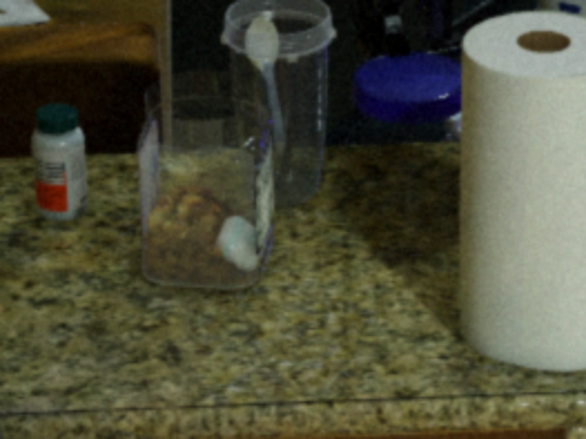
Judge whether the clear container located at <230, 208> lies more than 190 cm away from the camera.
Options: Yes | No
Yes
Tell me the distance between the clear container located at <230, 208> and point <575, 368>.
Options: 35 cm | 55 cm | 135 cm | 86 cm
35 cm
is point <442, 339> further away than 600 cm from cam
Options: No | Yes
No
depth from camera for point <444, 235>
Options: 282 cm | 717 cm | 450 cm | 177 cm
282 cm
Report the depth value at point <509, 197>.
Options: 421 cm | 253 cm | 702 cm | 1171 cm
253 cm
